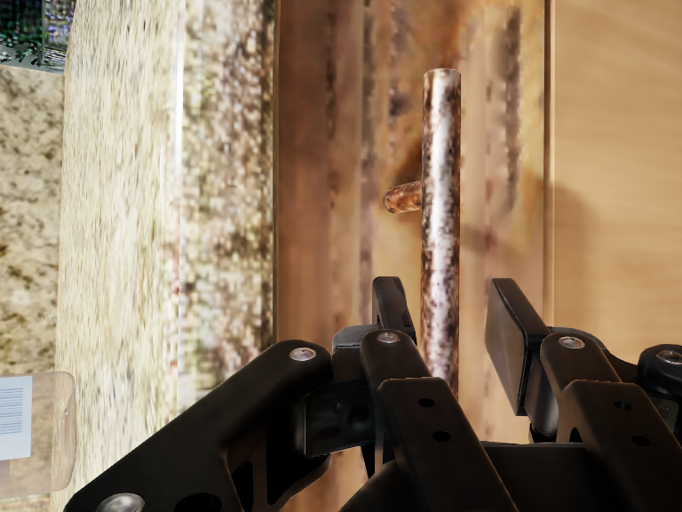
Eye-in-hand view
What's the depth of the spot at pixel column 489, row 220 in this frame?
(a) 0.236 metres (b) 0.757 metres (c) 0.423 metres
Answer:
(a)
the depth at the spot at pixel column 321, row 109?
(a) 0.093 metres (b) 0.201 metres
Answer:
(b)
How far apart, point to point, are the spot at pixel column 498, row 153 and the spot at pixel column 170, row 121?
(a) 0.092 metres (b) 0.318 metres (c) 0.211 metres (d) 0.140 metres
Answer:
(d)
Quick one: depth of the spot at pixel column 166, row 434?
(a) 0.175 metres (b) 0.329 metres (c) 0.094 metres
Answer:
(c)
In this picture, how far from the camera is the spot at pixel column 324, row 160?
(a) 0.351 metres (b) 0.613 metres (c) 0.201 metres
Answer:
(c)
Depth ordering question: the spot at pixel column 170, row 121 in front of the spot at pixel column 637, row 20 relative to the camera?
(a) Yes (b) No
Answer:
(a)
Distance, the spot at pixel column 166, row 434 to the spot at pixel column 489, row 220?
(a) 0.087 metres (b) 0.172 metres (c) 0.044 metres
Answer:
(b)
